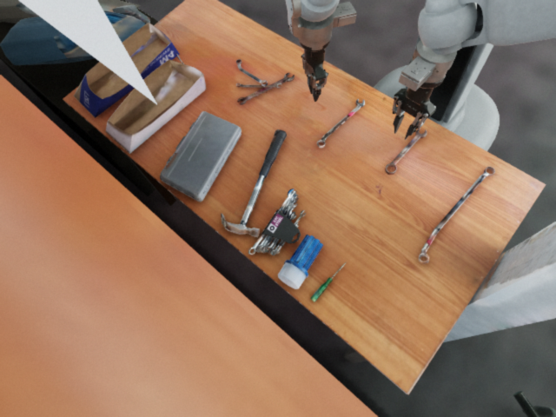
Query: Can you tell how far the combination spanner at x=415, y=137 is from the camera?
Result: 38.1 in
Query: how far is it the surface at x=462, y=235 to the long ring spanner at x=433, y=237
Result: 2.8 in
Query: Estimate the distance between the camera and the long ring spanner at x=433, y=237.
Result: 33.5 in
